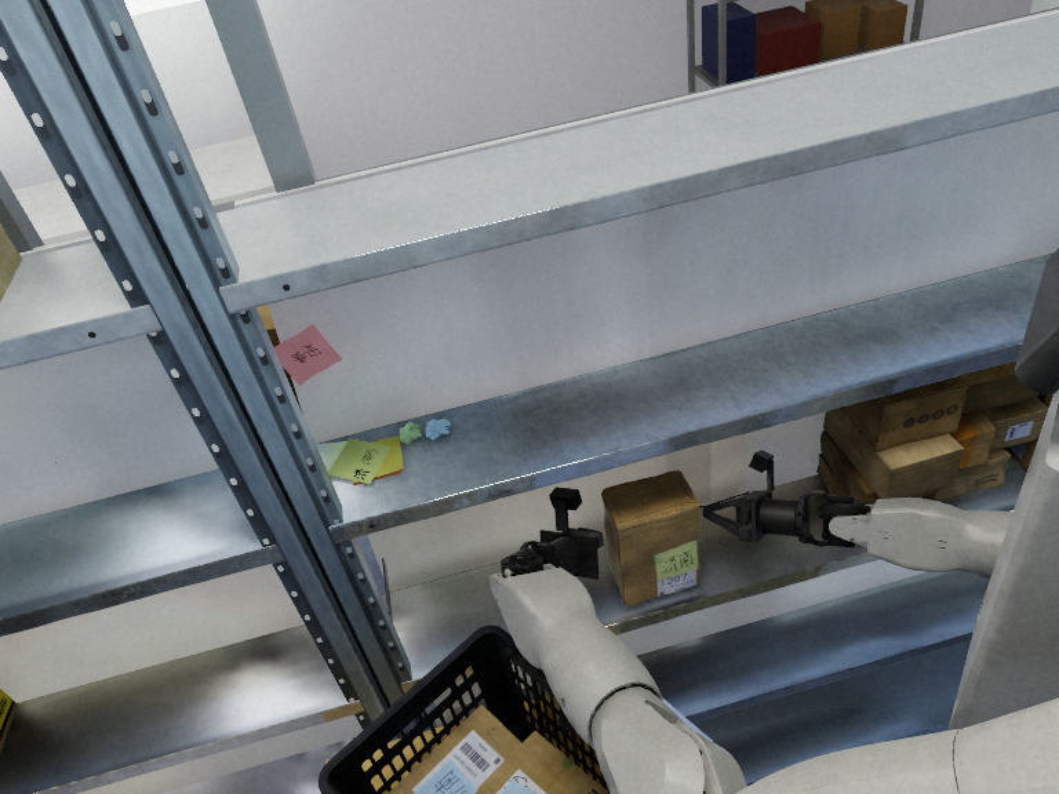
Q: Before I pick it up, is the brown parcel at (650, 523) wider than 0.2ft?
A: Yes
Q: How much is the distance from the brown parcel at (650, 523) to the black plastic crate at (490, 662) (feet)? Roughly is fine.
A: 1ft
